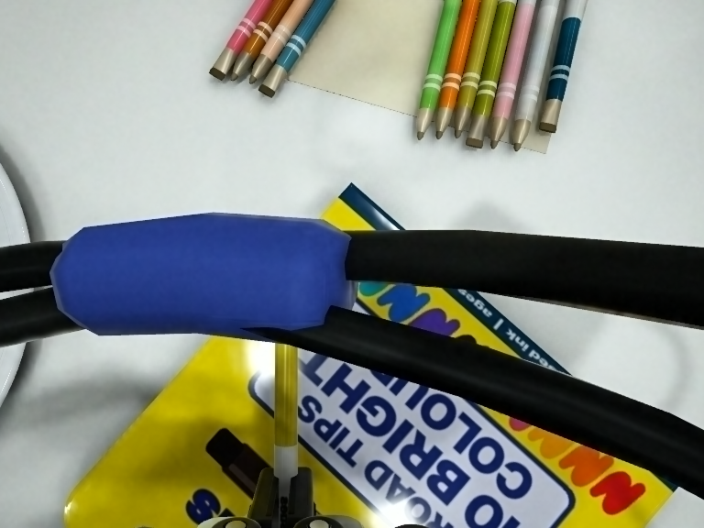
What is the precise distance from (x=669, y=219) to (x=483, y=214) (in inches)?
3.02

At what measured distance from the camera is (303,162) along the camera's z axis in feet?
0.62

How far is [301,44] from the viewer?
0.612 feet

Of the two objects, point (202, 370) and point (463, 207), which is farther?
point (463, 207)

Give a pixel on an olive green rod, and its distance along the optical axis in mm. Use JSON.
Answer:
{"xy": [502, 20], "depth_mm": 194}

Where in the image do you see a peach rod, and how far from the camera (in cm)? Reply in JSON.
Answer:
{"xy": [261, 61], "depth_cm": 18.4}

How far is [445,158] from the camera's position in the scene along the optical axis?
195 mm

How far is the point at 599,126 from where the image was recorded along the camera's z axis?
202mm

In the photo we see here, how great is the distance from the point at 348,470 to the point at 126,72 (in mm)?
186

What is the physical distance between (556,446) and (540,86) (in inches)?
5.69

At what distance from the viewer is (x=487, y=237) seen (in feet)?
0.12

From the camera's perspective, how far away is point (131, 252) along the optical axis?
41 mm

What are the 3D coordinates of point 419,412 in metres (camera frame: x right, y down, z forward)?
(0.024, 0.054, 0.167)

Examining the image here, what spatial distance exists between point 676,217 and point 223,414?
0.655 feet

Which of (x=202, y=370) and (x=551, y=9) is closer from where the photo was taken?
(x=202, y=370)

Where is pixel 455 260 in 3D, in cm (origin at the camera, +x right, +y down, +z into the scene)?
(0.8, 0.0, 3.7)

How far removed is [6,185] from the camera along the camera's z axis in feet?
0.55

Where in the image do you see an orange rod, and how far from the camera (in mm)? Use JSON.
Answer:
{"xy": [453, 87], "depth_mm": 189}

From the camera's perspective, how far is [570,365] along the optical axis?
193 millimetres
